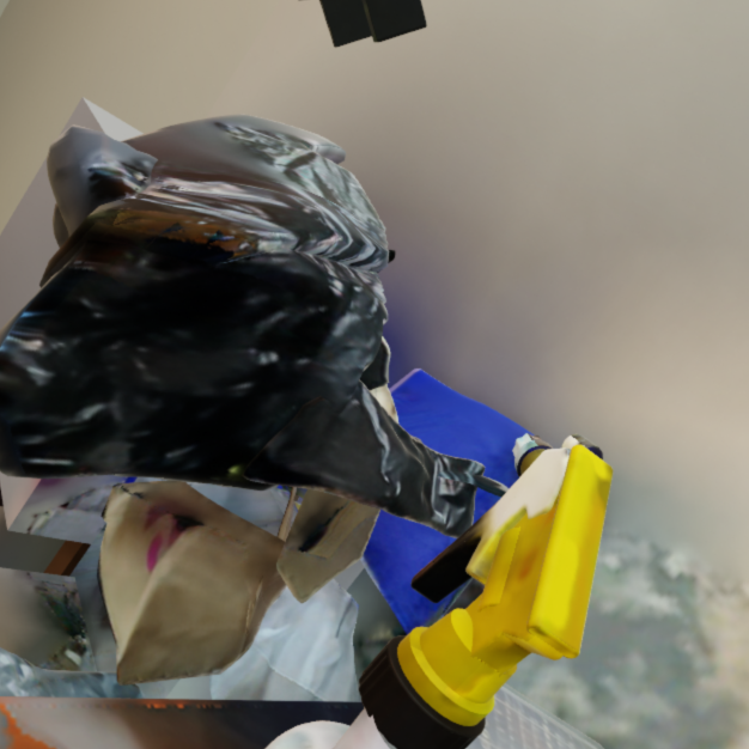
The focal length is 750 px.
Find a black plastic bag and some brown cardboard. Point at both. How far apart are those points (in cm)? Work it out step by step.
Black plastic bag: at (229, 338), depth ≈ 36.8 cm
Brown cardboard: at (177, 559), depth ≈ 50.4 cm
Offset across the image ≈ 15.8 cm
Depth offset = 50.4 - 36.8 = 13.6 cm
Distance = √(offset across the image² + depth offset²) = √(15.8² + 13.6²) = 20.8 cm
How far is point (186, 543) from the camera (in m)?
0.501
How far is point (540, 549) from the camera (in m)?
0.203
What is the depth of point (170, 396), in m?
0.368
